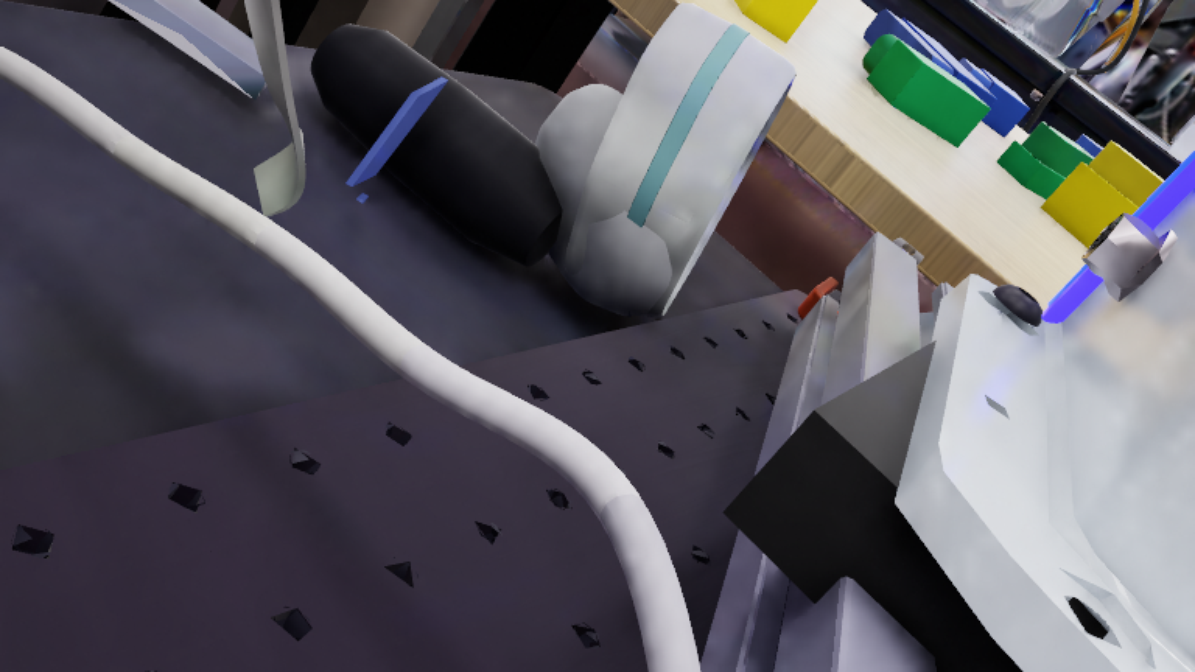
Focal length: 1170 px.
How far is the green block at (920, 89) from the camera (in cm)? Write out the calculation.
Physical span ≈ 8.4 cm
Edge pixels: (866, 52), (975, 127)
Span in pixels = sqrt((975 - 866)^2 + (127 - 52)^2) = 132 px
Depth = focal length * physical span / span in pixels = 1170 * 8.4 / 132 = 74.5 cm
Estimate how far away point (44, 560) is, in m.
0.149
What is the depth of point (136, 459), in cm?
17.3
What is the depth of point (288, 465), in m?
0.192
